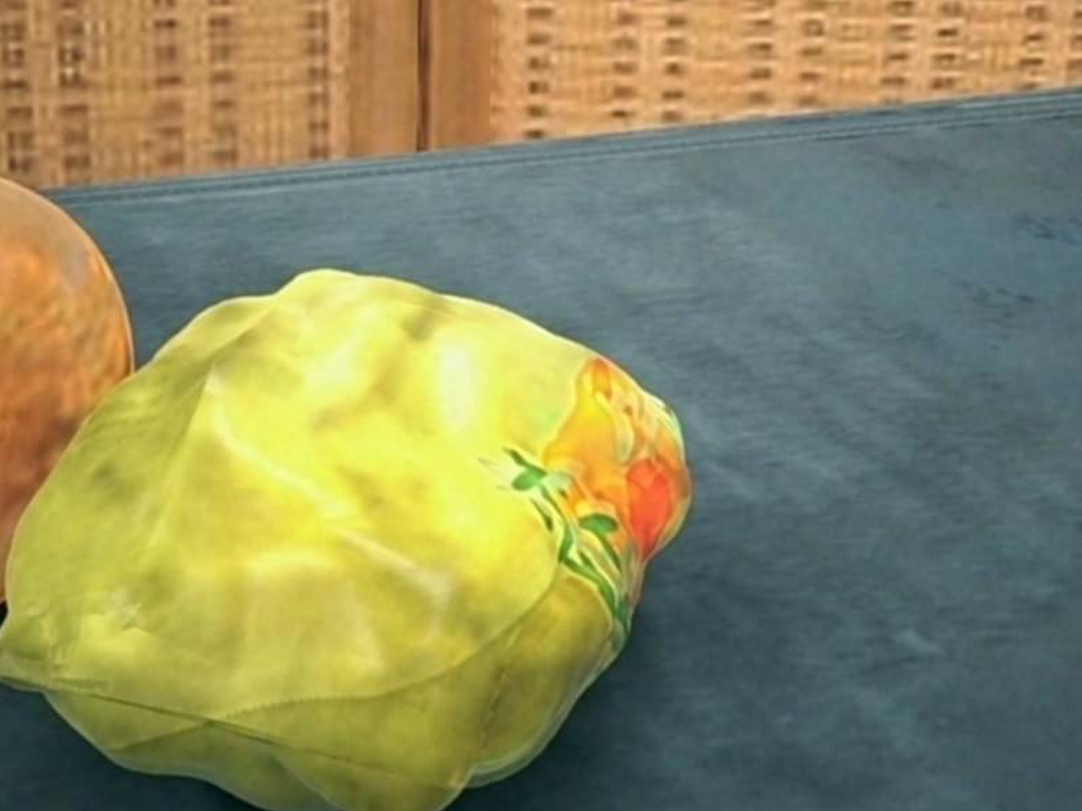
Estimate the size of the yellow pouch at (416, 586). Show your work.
True size ≈ 7.1 cm
Edge pixels: (79, 427), (600, 673)
Size in the image = sqrt((600 - 79)^2 + (673 - 427)^2) = 576 px
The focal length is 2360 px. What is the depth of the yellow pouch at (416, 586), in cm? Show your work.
Depth = focal length * true size / size in the image = 2360 * 7.1 / 576 = 29.1 cm
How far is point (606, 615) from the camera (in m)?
0.288
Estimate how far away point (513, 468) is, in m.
0.295
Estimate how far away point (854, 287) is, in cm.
46.9
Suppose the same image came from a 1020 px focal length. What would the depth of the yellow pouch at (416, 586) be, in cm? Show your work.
Depth = focal length * true size / size in the image = 1020 * 7.1 / 576 = 12.6 cm
